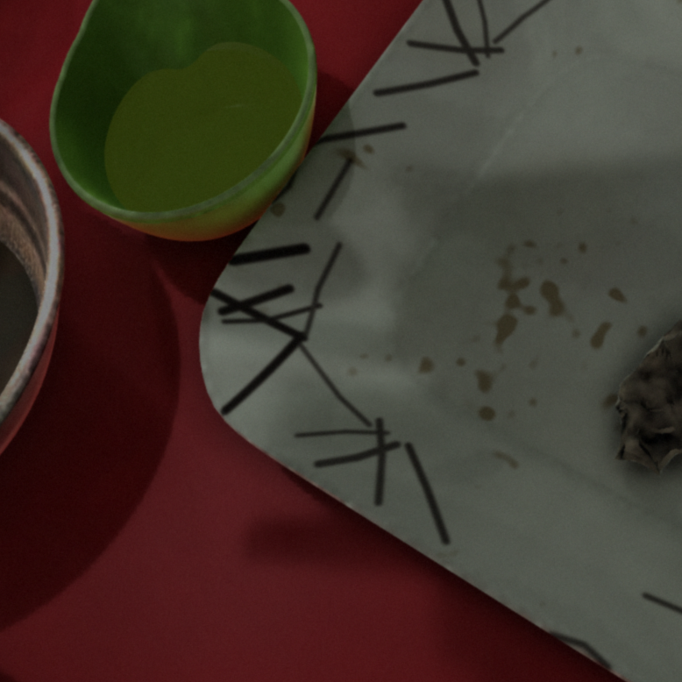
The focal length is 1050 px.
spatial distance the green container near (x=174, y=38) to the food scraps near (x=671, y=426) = 20 centimeters
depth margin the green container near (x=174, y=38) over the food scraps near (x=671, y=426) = 8 centimeters
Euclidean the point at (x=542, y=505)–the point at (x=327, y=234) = 10 centimeters
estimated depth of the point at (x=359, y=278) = 31 centimeters
